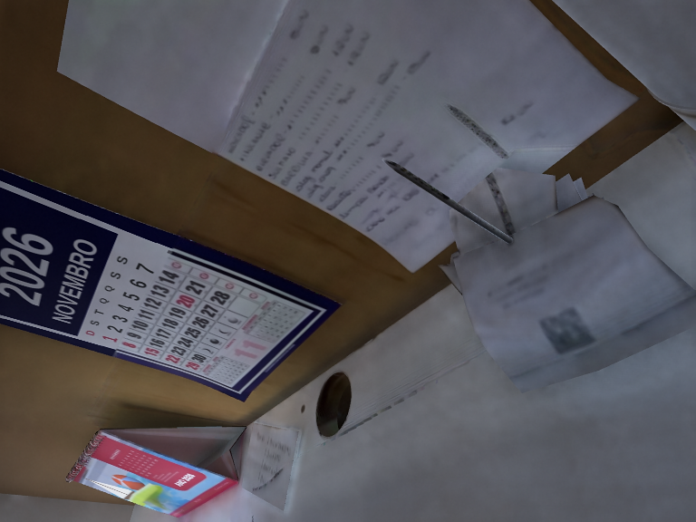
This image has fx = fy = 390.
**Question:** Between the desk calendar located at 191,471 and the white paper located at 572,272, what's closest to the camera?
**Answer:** Should be the white paper.

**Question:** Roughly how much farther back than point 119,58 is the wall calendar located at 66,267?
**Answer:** 0.095 m more distance.

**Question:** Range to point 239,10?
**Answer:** It's about 0.153 m away.

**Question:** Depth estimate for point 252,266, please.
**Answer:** Point 252,266 sits about 0.271 m away.

